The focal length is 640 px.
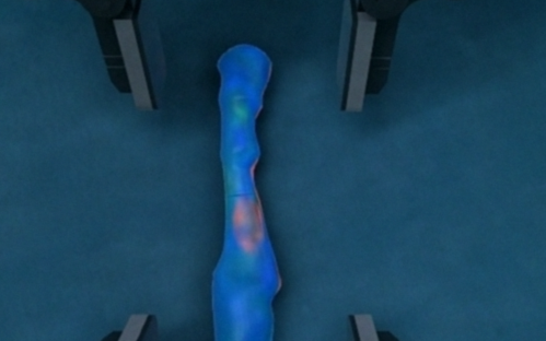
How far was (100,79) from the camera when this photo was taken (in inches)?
9.25

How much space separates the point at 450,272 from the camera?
21.8 cm

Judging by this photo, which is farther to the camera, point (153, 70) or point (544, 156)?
point (544, 156)

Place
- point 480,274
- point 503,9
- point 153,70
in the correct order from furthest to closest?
point 503,9 → point 480,274 → point 153,70

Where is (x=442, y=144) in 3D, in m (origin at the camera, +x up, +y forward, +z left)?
(0.009, 0.229, -0.061)

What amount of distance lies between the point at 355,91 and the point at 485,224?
7.1cm

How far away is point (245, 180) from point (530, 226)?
10.1cm

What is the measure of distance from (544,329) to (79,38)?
0.20 metres

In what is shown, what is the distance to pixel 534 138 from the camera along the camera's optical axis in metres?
0.23

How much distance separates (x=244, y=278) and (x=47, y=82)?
4.06 inches

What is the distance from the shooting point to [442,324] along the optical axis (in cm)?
21.4

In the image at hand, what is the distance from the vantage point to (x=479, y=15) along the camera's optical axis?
0.787ft

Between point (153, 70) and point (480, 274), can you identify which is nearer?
point (153, 70)

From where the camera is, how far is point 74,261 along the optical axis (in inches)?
8.66

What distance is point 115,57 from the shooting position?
191 mm

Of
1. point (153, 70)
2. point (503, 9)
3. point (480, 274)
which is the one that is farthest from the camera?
point (503, 9)

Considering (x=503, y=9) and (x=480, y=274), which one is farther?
(x=503, y=9)

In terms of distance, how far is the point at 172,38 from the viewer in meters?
0.24

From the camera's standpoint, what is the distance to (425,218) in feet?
0.73

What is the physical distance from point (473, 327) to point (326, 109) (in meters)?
0.09

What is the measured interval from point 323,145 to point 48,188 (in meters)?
0.10

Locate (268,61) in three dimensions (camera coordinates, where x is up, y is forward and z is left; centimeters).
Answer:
(3.8, 22.5, 0.1)

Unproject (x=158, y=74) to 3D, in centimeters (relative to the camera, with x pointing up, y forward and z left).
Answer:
(3.0, 20.3, 3.6)
